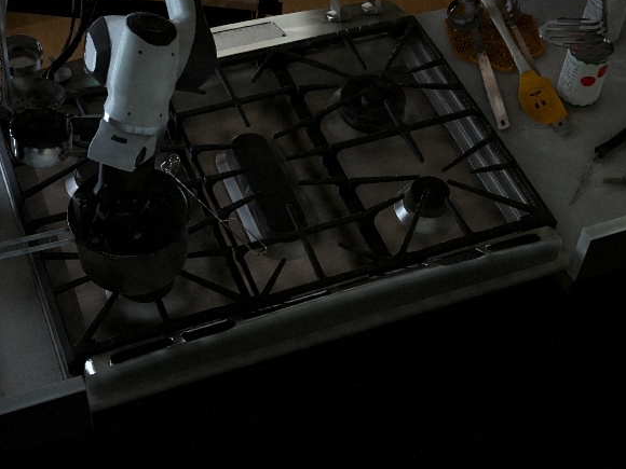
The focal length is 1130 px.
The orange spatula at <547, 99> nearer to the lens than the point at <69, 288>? nope
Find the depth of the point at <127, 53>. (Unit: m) 1.46 meters
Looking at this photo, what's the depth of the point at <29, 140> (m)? 1.35 meters
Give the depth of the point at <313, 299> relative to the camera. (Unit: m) 1.61 meters
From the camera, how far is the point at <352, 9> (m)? 2.13 meters
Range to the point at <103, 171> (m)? 1.55 meters
